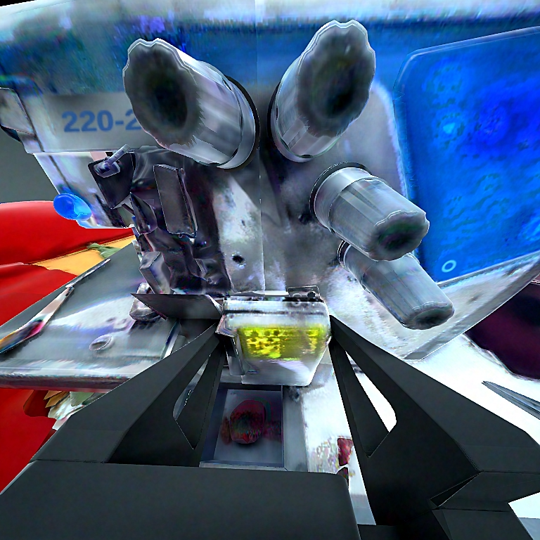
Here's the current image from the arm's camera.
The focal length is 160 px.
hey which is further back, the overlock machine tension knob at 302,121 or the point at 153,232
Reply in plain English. Of the overlock machine tension knob at 302,121 and the point at 153,232, the one with the larger depth is the point at 153,232.
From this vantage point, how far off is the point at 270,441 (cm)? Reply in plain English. In camera coordinates, the point at 270,441 has a depth of 21.2 centimeters.
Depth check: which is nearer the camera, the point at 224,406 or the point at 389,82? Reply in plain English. Looking at the point at 224,406 and the point at 389,82, what sits nearer the lens is the point at 389,82.
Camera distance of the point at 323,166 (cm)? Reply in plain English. The point at 323,166 has a depth from the camera of 6.9 centimeters.
